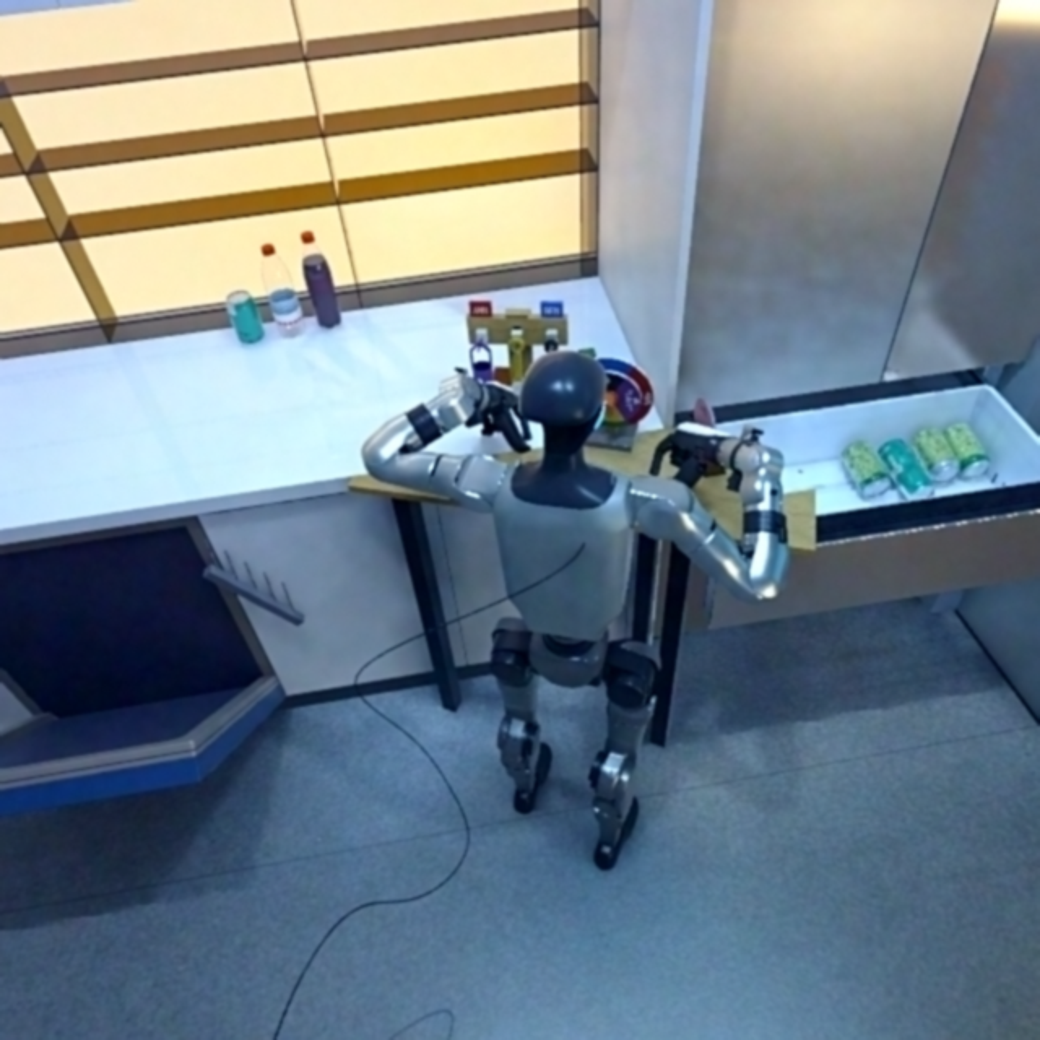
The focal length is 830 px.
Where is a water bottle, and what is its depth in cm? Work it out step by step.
Pixel: (280, 303)
Edge pixels: (266, 243), (294, 337)
Apparent span = sqrt((294 - 266)^2 + (337 - 243)^2) = 98 px
Real span: about 22.5 cm
Depth = focal length * real span / apparent span = 830 * 22.5 / 98 = 190.6 cm
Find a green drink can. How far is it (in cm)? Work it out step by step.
Pixel: (855, 459)
Edge pixels: (852, 443), (880, 493)
Apparent span = sqrt((880 - 852)^2 + (493 - 443)^2) = 57 px
Real span: about 12.7 cm
Depth = focal length * real span / apparent span = 830 * 12.7 / 57 = 184.9 cm
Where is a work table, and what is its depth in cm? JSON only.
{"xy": [426, 602], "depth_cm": 188.1}
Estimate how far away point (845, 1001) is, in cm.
171.5
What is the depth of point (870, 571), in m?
1.58
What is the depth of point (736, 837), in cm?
195.9
